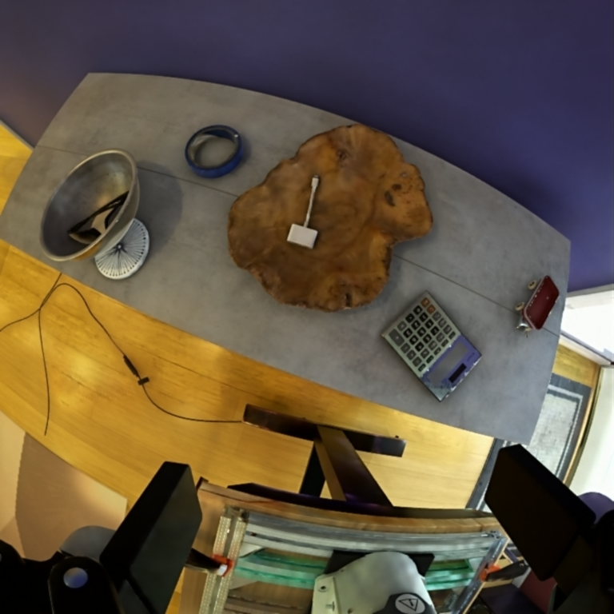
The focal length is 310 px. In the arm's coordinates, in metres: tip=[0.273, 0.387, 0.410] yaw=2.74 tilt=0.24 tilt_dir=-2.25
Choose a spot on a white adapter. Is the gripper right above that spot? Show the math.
White adapter: at (294, 235)
Where the gripper would land: (299, 366)
Gap right in the image ≈ -0.007 m
Gap up in the image ≈ 0.184 m
Image right, in the arm's axes = (cos(yaw), sin(yaw)) = (cos(2.74), sin(2.74)) = (-0.920, 0.391)
Image up, in the arm's axes = (-sin(yaw), cos(yaw)) = (-0.391, -0.920)
Move = gap right * image right + gap up * image up = -0.007 * (-0.920, 0.391) + 0.184 * (-0.391, -0.920) = (-0.066, -0.172) m
Target = tip + move = (0.273, 0.387) + (-0.066, -0.172) = (0.207, 0.215) m
Length of the move = sqrt((-0.066)^2 + (-0.172)^2) = 0.184 m
Lined up (within 0.02 m)? 0.184 >= 0.02, so no
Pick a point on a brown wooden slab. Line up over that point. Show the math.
Brown wooden slab: at (382, 204)
Where the gripper would land: (299, 366)
Gap right in the image ≈ 0.126 m
Gap up in the image ≈ 0.240 m
Image right, in the arm's axes = (cos(yaw), sin(yaw)) = (cos(2.74), sin(2.74)) = (-0.920, 0.391)
Image up, in the arm's axes = (-sin(yaw), cos(yaw)) = (-0.391, -0.920)
Move = gap right * image right + gap up * image up = 0.126 * (-0.920, 0.391) + 0.240 * (-0.391, -0.920) = (-0.210, -0.172) m
Target = tip + move = (0.273, 0.387) + (-0.210, -0.172) = (0.063, 0.215) m
Length of the move = sqrt((-0.210)^2 + (-0.172)^2) = 0.271 m
Lined up before the move (within 0.02 m)? 0.271 >= 0.02, so no
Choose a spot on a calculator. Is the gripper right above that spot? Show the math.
Calculator: at (422, 332)
Where the gripper would land: (299, 366)
Gap right in the image ≈ 0.182 m
Gap up in the image ≈ 0.045 m
Image right, in the arm's axes = (cos(yaw), sin(yaw)) = (cos(2.74), sin(2.74)) = (-0.920, 0.391)
Image up, in the arm's axes = (-sin(yaw), cos(yaw)) = (-0.391, -0.920)
Move = gap right * image right + gap up * image up = 0.182 * (-0.920, 0.391) + 0.045 * (-0.391, -0.920) = (-0.185, 0.030) m
Target = tip + move = (0.273, 0.387) + (-0.185, 0.030) = (0.088, 0.417) m
Length of the move = sqrt((-0.185)^2 + 0.030^2) = 0.187 m
Lined up (within 0.02 m)? 0.187 >= 0.02, so no
